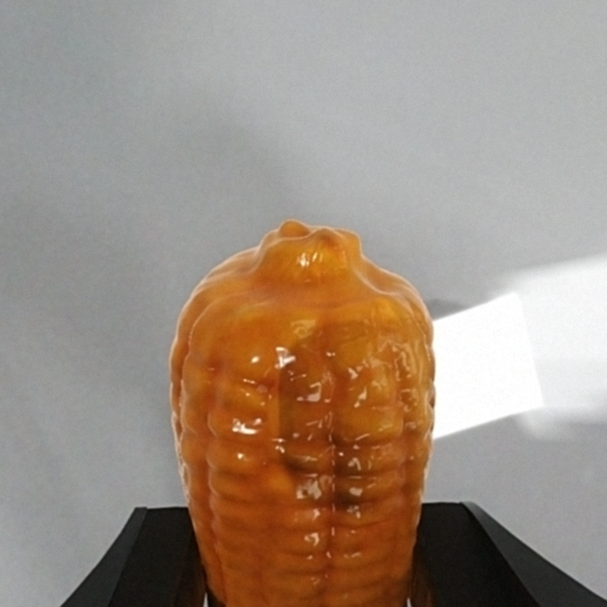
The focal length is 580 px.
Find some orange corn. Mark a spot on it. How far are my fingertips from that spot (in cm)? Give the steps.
Where the fingertips would meet: pixel (303, 545), depth ≈ 12.0 cm
Orange corn: pixel (300, 461), depth ≈ 7.6 cm
Ahead = object depth - fingertip depth = 7.6 - 12.0 = -4.4 cm
Right of the fingertips ≈ 0.0 cm
Down from the fingertips ≈ -2.5 cm
Distance = √(ahead² + right² + down²) = √((-4.4)² + 0.0² + (-2.5)²) = 5.1 cm
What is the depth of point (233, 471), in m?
0.079
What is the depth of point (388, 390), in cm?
7.8
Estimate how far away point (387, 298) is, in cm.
8.0
